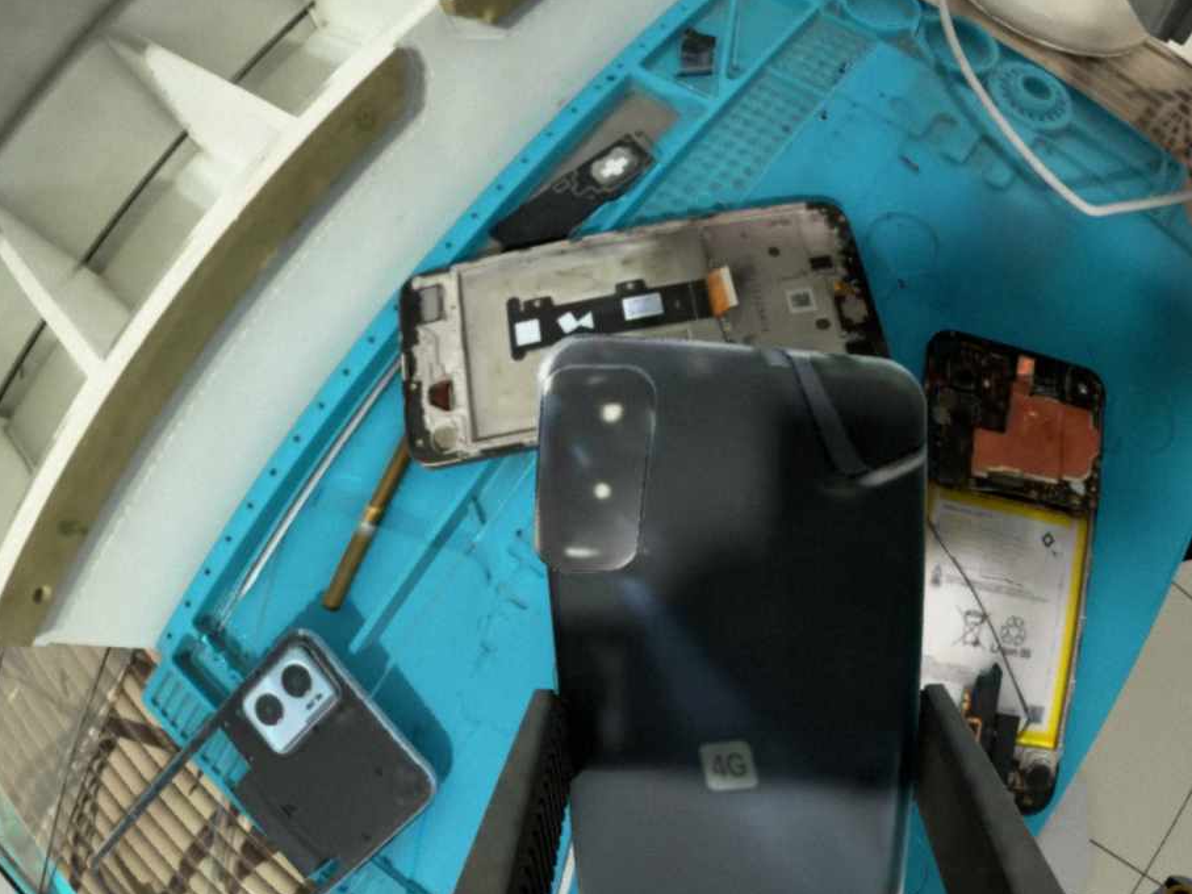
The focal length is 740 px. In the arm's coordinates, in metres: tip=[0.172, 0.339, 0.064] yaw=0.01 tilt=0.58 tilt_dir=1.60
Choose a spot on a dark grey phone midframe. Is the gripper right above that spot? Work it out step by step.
Dark grey phone midframe: pixel (331, 780)
Going straight down, the gripper lands at: (727, 681)
Offset right in the picture: about -0.129 m
Offset up in the picture: about -0.037 m
Picture right, in the arm's axes = (cos(yaw), sin(yaw)) = (cos(0.01), sin(0.01)) = (1.000, 0.010)
Picture up, in the arm's axes = (-sin(yaw), cos(yaw)) = (-0.010, 1.000)
Move = offset right * picture right + offset up * picture up = -0.129 * (1.000, 0.010) + (-0.037) * (-0.010, 1.000) = (-0.129, -0.038) m
Goal = tip + move = (0.172, 0.339) + (-0.129, -0.038) = (0.043, 0.301) m
Distance to move = sqrt((-0.129)^2 + (-0.038)^2) = 0.134 m
Lined up (within 0.02 m)? 0.134 >= 0.02, so no
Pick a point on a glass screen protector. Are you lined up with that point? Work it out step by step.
Glass screen protector: pixel (24, 799)
Going straight down, the gripper lands at: (727, 681)
Offset right in the picture: about -0.311 m
Offset up in the picture: about -0.076 m
Picture right, in the arm's axes = (cos(yaw), sin(yaw)) = (cos(0.01), sin(0.01)) = (1.000, 0.010)
Picture up, in the arm's axes = (-sin(yaw), cos(yaw)) = (-0.010, 1.000)
Move = offset right * picture right + offset up * picture up = -0.311 * (1.000, 0.010) + (-0.076) * (-0.010, 1.000) = (-0.310, -0.079) m
Goal = tip + move = (0.172, 0.339) + (-0.310, -0.079) = (-0.138, 0.260) m
Distance to move = sqrt((-0.310)^2 + (-0.079)^2) = 0.320 m
Lined up (within 0.02 m)? 0.320 >= 0.02, so no
